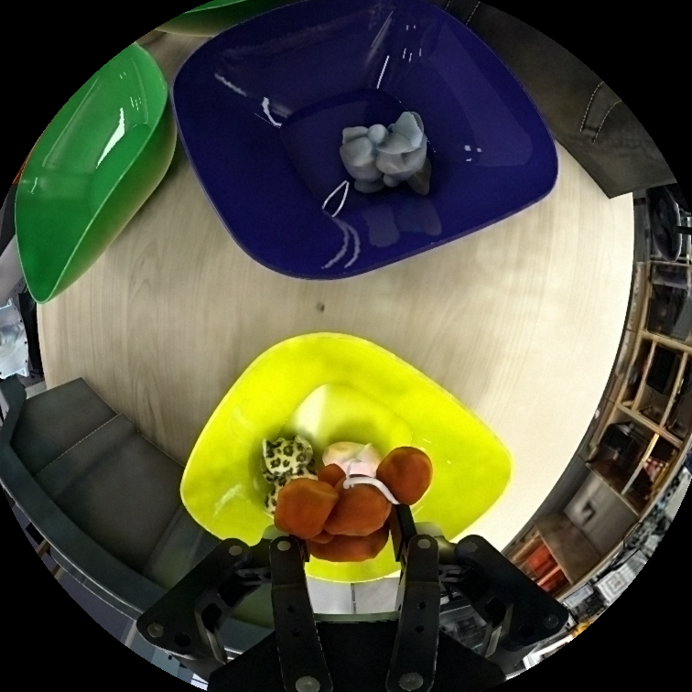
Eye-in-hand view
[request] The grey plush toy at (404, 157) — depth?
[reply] Approximately 4.5 in
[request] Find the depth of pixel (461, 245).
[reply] Approximately 6.9 in
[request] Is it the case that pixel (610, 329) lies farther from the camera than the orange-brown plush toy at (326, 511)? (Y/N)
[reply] Y
